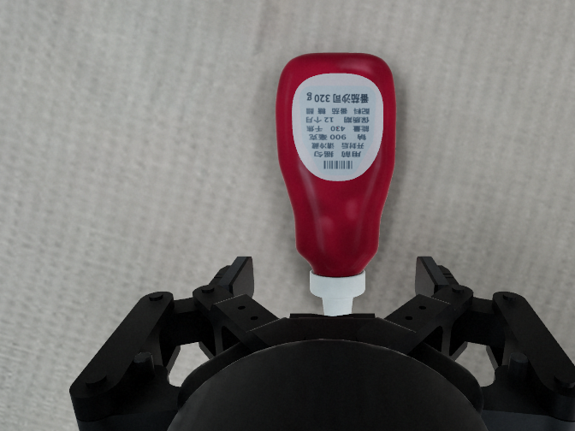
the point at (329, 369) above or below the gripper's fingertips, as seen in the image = Below.
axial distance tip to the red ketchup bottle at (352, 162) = 4.8 cm.
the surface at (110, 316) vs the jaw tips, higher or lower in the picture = Lower.
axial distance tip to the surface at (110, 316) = 7.3 cm.
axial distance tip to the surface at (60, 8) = 11.0 cm.
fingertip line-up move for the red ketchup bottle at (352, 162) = Right by 1.1 cm / up by 5.2 cm.
